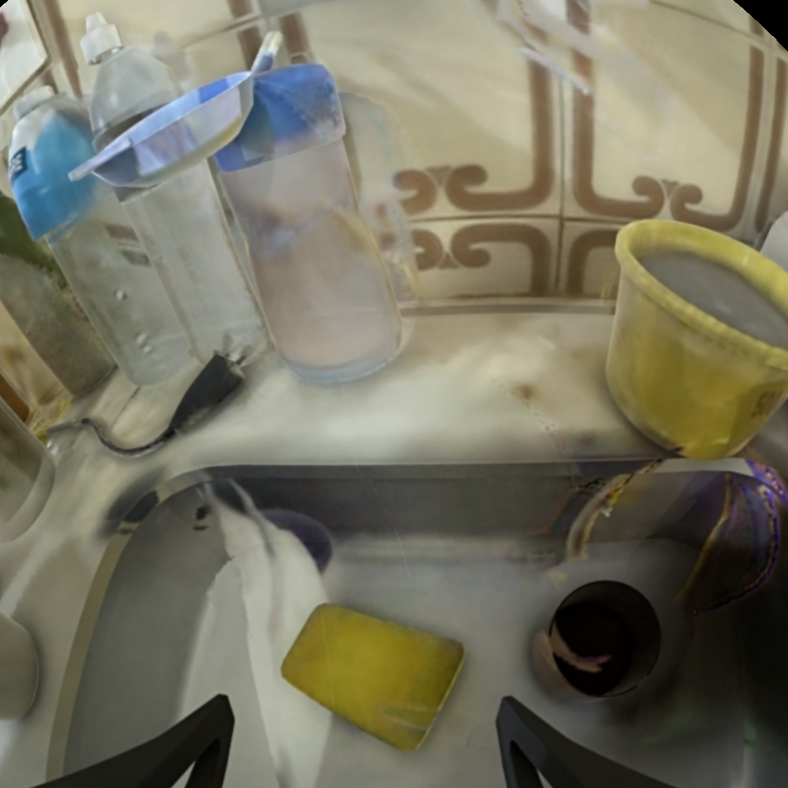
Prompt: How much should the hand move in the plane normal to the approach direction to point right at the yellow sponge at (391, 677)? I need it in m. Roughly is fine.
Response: right 0.01 metres, then down 0.08 metres

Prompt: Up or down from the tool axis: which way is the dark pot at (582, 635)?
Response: down

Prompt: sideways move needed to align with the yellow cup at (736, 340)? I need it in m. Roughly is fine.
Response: right 0.12 metres

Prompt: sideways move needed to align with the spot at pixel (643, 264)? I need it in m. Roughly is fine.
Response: right 0.14 metres

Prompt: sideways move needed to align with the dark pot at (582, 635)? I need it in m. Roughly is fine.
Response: right 0.15 metres

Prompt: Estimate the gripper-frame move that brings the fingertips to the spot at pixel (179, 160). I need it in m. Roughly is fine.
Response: left 0.06 metres, then up 0.17 metres, then forward 0.02 metres

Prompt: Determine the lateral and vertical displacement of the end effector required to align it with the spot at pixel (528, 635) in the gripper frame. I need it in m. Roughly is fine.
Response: right 0.11 metres, then down 0.07 metres

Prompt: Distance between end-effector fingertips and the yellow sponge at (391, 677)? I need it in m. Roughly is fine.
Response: 0.13 metres

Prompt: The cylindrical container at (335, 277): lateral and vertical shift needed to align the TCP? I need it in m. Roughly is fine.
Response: left 0.01 metres, then up 0.15 metres

